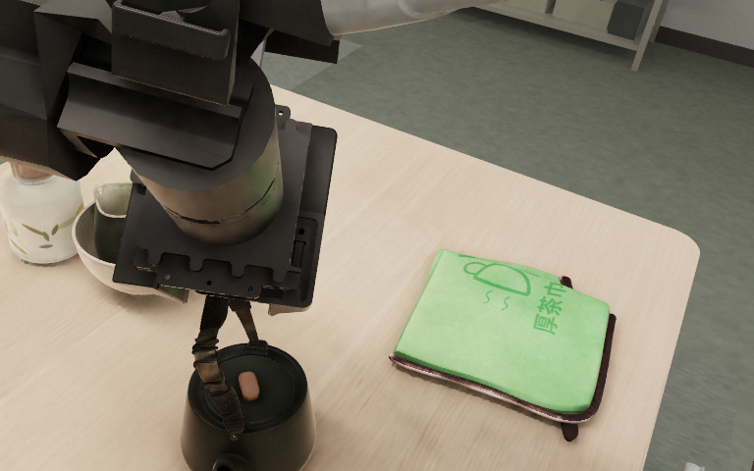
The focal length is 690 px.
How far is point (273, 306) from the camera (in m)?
0.36
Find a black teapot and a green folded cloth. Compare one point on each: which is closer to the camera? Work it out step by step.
Black teapot: at (276, 438), depth ≈ 43.9 cm
Green folded cloth: at (560, 379), depth ≈ 56.1 cm
Comparison: 43.9 < 56.1
Closer to the camera: black teapot
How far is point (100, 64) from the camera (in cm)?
23.3
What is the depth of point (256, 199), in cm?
27.8
